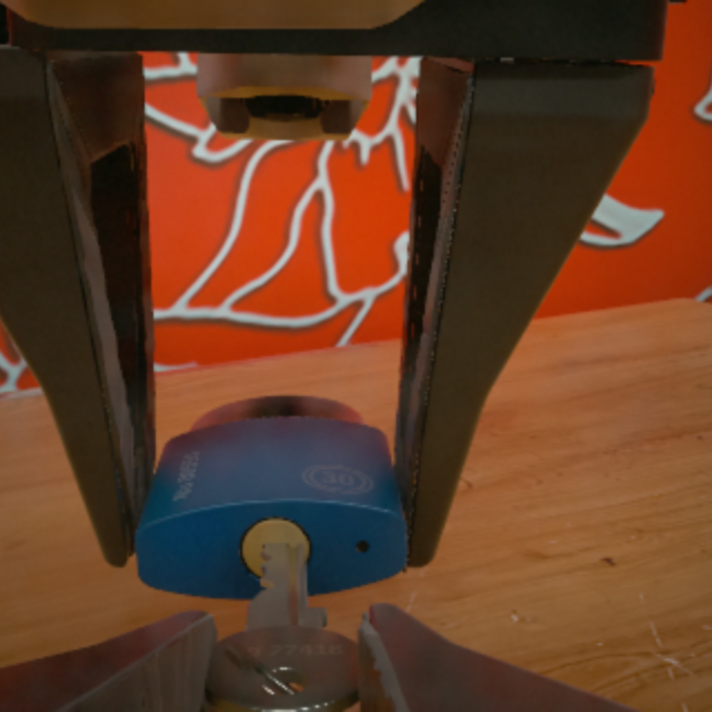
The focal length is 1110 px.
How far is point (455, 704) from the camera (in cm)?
7.3
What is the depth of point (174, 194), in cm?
56.8
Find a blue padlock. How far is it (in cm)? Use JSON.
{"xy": [261, 486], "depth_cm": 15.6}
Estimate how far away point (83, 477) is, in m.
0.150
